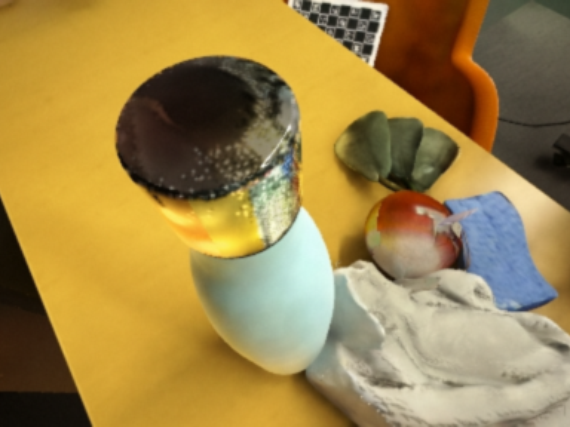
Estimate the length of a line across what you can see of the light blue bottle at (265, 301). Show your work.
Actual span ≈ 5.3 cm
Endpoints: (210, 322), (333, 276)
Apparent span = √((333 - 210)² + (322 - 276)²) = 131 px
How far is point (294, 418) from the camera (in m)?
0.270
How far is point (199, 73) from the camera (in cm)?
6.9
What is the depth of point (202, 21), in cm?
51.8
